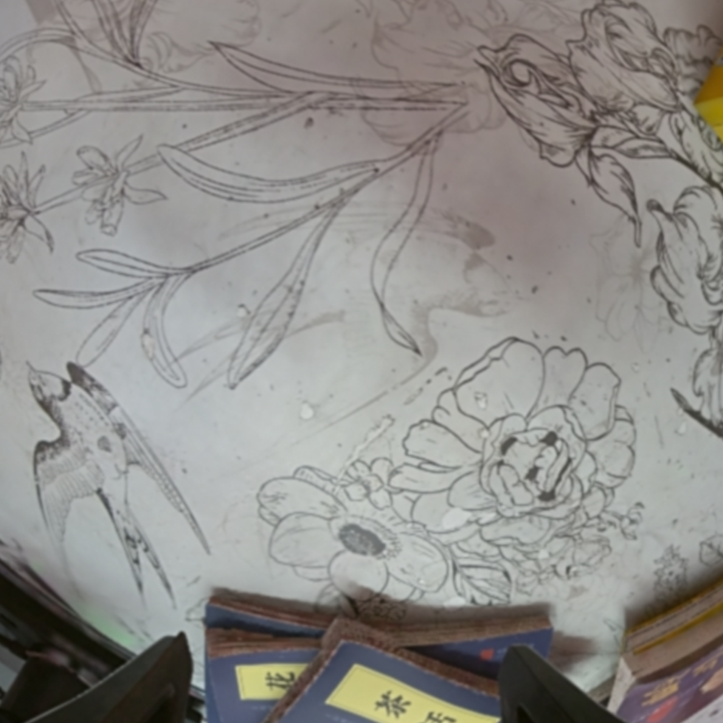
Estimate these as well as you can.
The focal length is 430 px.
**Question:** What is the Euclidean distance from the gripper fingertips to the dark blue book at 262,660? Give it in cm. Leave out the unit.
**Answer:** 12

**Question:** in the cam frame, jaws up or down toward the surface at 362,67
**Answer:** up

**Question:** Is the surface at 461,396 on the gripper's line, within 3 cm? (yes/no)
**Answer:** no

**Question:** In the tool frame, what is the left/right and up/down move toward the surface at 337,92? Give it in cm.
**Answer:** 1 to the left; 15 up

